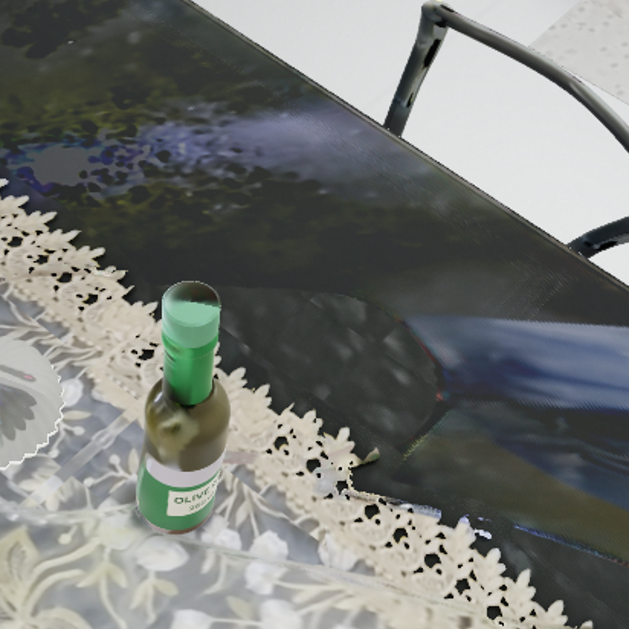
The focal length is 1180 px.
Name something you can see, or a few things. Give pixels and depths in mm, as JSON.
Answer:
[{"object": "olive oil bottle", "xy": [179, 443], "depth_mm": 710}]

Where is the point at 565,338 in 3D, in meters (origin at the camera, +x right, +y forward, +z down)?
(0.202, 0.947, 0.019)

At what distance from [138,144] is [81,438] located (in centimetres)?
29.9

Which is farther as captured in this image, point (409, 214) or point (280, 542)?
point (409, 214)

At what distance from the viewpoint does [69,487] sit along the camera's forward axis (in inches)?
32.05

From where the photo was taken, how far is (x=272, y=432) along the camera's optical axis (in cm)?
85.9

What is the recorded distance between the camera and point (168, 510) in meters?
0.772

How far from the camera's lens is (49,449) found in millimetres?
830

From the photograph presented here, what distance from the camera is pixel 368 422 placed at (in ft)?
2.878

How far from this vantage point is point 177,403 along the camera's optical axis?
697 millimetres

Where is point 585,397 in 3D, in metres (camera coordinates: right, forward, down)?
(0.210, 0.913, 0.065)

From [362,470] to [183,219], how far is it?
270 millimetres

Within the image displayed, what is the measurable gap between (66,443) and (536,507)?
0.338 metres

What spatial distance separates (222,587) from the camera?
0.782m

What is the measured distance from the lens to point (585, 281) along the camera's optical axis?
3.234 feet

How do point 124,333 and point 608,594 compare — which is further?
point 124,333

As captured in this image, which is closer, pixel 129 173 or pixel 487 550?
pixel 487 550

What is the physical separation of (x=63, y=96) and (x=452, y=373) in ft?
1.402
